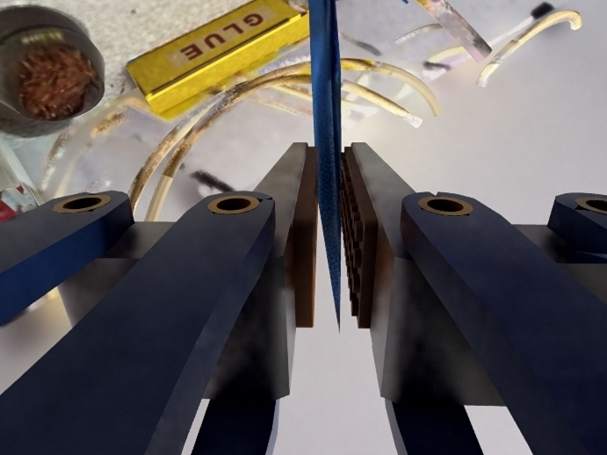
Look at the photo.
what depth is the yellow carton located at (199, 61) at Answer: about 0.309m
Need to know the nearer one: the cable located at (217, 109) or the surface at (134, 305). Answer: the surface at (134, 305)
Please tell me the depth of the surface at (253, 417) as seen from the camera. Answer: about 0.045m
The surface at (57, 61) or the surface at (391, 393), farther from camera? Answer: the surface at (57, 61)
